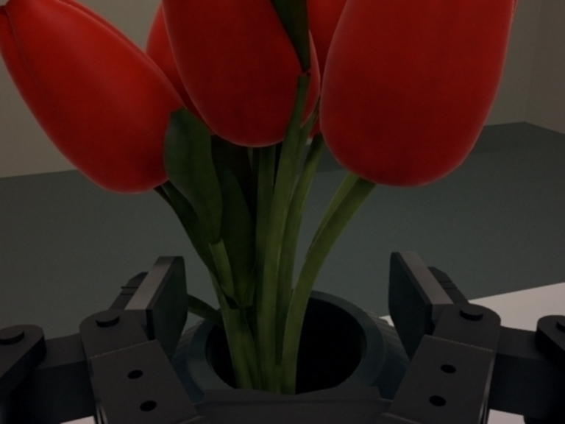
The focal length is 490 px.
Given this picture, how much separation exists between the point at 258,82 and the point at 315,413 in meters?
0.07

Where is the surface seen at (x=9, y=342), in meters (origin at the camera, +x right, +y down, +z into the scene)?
(-0.056, 0.027, 0.100)

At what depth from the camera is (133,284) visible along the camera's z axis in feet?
0.45

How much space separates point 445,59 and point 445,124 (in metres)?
0.01

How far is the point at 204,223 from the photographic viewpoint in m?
0.13

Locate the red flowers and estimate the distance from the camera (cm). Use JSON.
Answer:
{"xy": [218, 107], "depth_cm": 11.2}

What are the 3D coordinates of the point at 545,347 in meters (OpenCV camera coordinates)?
(0.054, 0.028, 0.100)

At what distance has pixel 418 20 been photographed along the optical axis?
79 millimetres

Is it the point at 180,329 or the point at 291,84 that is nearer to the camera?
the point at 291,84

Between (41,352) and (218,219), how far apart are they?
0.170 ft

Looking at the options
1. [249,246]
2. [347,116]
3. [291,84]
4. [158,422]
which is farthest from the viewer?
[249,246]

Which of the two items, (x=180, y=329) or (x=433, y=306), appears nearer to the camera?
(x=433, y=306)

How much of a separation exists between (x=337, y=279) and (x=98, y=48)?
1.95m

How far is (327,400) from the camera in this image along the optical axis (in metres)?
0.08

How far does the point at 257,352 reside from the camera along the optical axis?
153mm

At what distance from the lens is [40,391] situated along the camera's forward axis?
0.10 metres

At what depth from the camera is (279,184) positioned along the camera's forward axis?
125 millimetres

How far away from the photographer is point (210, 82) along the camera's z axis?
0.352 ft
